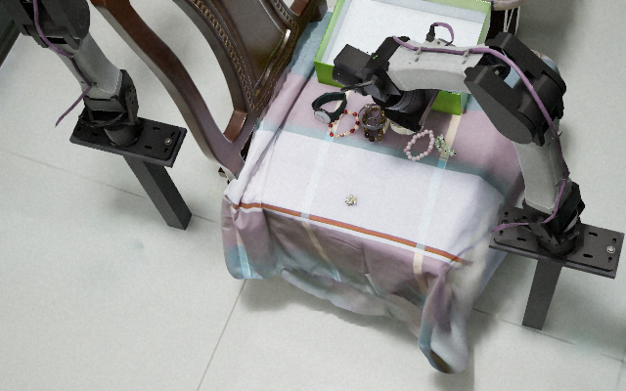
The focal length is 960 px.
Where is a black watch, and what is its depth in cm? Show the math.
Position in the image: (318, 111)
Edges: (320, 95), (340, 115)
Size in the image = √((340 - 320)² + (115 - 95)²) = 28 px
True size ≈ 5.3 cm
Depth = focal length × true size / size in the image = 960 × 5.3 / 28 = 181.7 cm
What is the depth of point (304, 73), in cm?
177.6
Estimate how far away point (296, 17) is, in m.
1.731
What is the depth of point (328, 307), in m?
2.045
